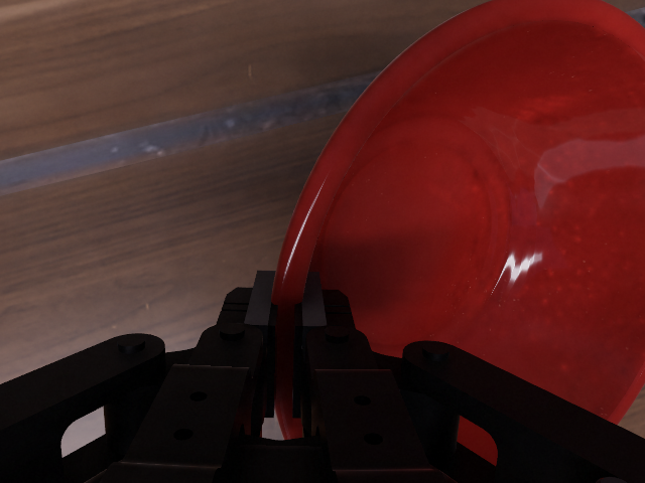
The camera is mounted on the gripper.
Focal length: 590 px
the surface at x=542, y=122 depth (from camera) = 8.3 inches
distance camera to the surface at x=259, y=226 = 14.2 inches
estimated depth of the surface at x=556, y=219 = 9.1 inches
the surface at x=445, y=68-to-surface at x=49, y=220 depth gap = 6.7 inches
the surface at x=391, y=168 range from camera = 8.0 inches
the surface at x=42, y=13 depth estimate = 13.8 inches
